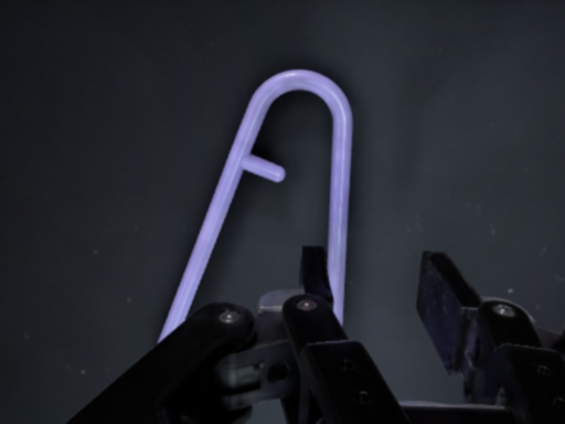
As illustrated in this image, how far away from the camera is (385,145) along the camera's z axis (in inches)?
7.43

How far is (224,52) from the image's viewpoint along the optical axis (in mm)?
178

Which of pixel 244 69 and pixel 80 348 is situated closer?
pixel 244 69

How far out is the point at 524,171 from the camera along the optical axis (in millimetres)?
193

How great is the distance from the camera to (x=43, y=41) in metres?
0.175

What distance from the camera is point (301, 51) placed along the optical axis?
17.8 centimetres

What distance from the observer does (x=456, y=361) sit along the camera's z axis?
13.6 cm

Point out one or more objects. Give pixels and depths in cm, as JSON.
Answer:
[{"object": "purple coat hanger", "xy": [248, 137], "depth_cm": 18.1}]

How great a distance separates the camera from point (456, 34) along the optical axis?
0.177 m

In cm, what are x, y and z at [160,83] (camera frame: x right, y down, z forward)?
(-4.3, -4.5, 18.1)

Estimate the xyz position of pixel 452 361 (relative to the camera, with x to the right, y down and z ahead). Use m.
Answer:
(0.045, 0.040, 0.136)

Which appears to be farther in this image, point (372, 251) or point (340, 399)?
point (372, 251)

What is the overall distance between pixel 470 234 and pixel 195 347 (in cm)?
13.3

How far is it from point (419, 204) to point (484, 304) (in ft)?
0.244

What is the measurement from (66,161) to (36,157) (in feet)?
0.035

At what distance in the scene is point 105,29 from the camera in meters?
0.175

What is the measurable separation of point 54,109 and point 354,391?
14.9 centimetres

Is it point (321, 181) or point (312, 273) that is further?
point (321, 181)
